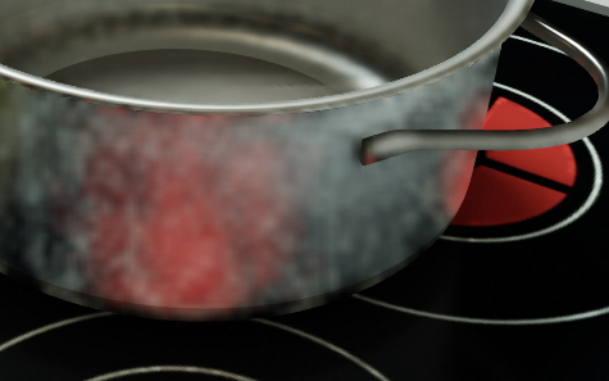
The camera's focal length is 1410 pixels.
camera-to-pot @ (283,94) distance - 30.5 cm
camera depth of the point at (444,4) - 29.2 cm
nearer the camera, the point at (572,235) or the point at (257,173) - the point at (257,173)
closer to viewer the point at (553,335) vs the point at (72,36) - the point at (553,335)
est. distance the point at (553,335) to the pot @ (283,94) - 8.5 cm
